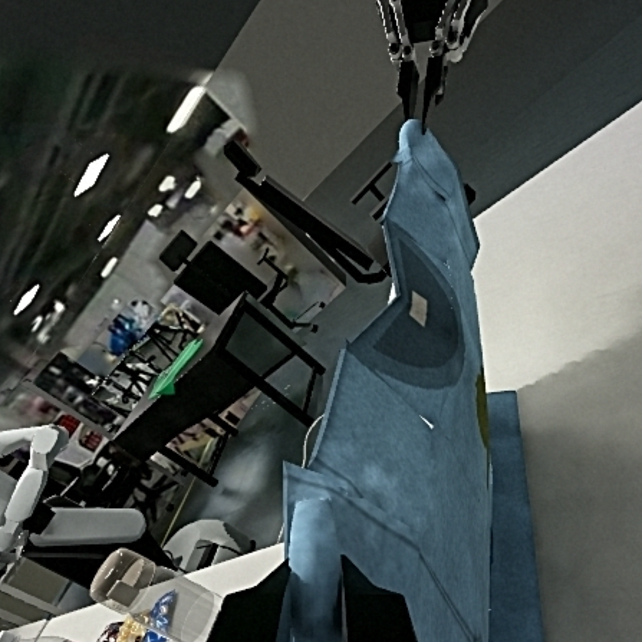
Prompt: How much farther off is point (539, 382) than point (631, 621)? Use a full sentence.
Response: The range offset of point (539, 382) beyond point (631, 621) is 20.7 centimeters.

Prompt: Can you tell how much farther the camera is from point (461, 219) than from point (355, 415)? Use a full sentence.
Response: The front-to-back separation from point (355, 415) back to point (461, 219) is 24.6 centimeters.

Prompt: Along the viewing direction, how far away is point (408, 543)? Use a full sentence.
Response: The camera sees point (408, 543) at a depth of 15.1 centimeters.

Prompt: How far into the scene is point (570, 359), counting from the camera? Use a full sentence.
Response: In camera coordinates, point (570, 359) has a depth of 46.6 centimeters.

